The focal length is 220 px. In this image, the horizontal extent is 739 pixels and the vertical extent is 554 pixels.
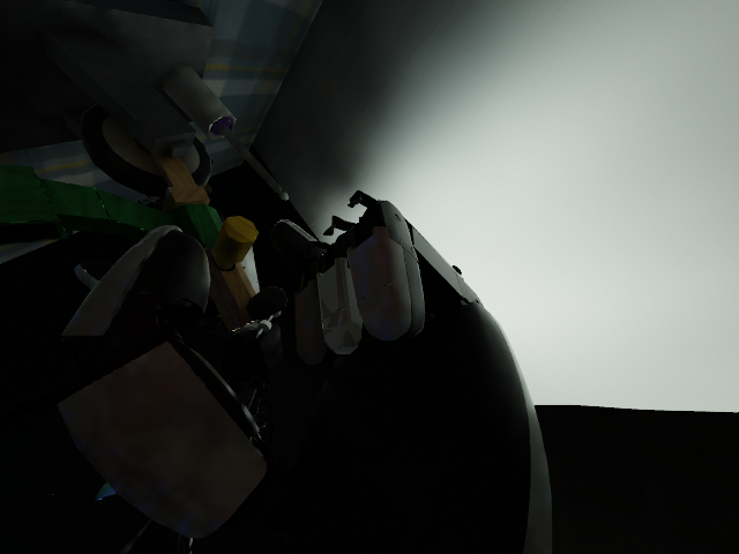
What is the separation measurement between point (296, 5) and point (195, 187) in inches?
8.04

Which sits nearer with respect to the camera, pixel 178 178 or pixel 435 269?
pixel 435 269

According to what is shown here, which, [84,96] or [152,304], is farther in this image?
[84,96]

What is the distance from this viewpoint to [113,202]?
112 millimetres

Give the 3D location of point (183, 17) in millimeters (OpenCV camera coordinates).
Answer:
(-114, -158, 133)

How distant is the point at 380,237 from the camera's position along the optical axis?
0.06 meters

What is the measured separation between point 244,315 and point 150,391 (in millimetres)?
78

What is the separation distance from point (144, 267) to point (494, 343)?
0.12m

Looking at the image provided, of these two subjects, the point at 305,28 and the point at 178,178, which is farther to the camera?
the point at 305,28

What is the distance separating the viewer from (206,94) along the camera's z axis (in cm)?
16.0

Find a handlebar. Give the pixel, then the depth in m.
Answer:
(240, 311), 0.134 m

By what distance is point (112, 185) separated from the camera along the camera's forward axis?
21.3 cm

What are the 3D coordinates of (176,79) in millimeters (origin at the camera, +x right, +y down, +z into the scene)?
(-135, -138, 152)

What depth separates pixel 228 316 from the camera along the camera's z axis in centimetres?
13.3

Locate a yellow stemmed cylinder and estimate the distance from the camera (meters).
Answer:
[237,239], 0.104 meters

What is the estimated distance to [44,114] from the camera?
4.76 inches

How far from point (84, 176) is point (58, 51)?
12.9cm

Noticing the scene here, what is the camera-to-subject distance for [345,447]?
0.238 feet

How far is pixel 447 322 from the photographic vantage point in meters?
0.08
